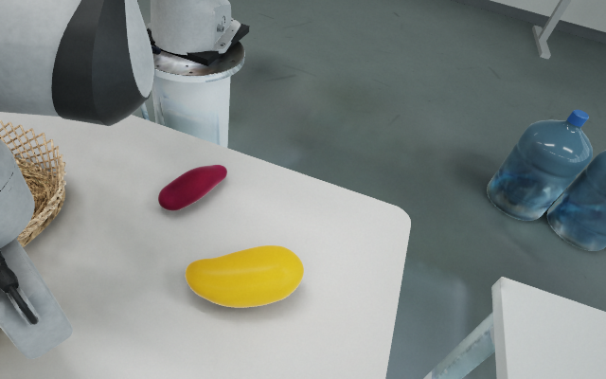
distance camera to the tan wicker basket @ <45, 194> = 0.52 m
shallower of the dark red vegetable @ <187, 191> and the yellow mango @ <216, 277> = the yellow mango
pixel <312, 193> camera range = 0.61 m
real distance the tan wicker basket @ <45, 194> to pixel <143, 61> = 0.33 m
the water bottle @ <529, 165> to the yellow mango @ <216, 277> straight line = 1.58 m
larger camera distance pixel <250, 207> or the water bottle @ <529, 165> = the water bottle @ <529, 165>
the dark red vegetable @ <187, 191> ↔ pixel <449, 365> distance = 0.52 m
